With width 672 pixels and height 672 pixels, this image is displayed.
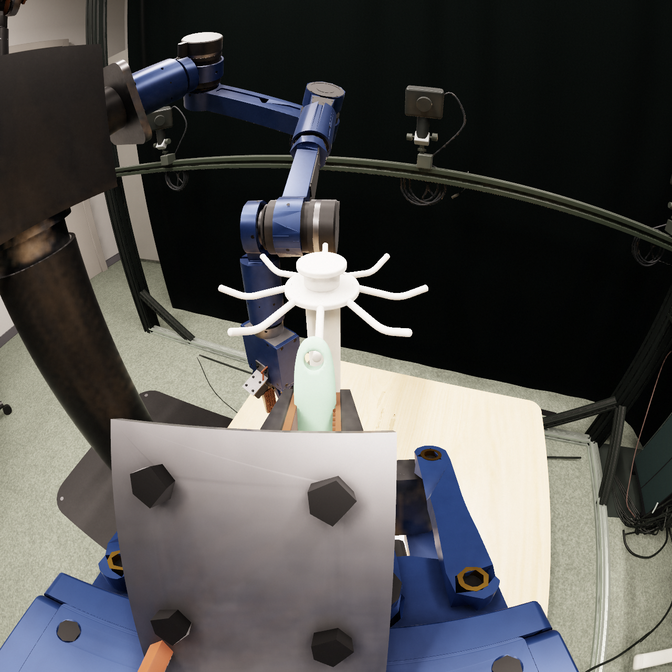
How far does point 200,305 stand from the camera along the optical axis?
6.314 ft

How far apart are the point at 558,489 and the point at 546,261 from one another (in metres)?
0.891

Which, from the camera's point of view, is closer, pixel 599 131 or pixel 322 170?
pixel 599 131

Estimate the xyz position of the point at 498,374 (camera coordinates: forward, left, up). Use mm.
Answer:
(1505, -779, -185)

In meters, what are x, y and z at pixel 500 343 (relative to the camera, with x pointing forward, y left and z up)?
(1.405, -0.735, -0.032)

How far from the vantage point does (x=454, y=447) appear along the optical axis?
1.865 ft

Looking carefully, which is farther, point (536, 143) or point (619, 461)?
point (619, 461)

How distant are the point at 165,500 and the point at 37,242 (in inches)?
20.67

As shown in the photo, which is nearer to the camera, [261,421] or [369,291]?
[369,291]

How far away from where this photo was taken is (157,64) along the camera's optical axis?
16.84 inches

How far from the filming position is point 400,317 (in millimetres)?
1511

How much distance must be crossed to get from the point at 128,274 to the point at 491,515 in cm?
187.0

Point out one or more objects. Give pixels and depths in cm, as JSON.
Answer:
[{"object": "white stand", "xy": [317, 297], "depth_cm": 17.1}]

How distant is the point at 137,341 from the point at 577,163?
7.435 ft

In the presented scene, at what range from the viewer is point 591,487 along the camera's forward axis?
101.4cm

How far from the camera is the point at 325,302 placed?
0.168 m

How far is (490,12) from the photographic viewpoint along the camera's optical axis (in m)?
0.678

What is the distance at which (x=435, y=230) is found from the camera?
1237 millimetres
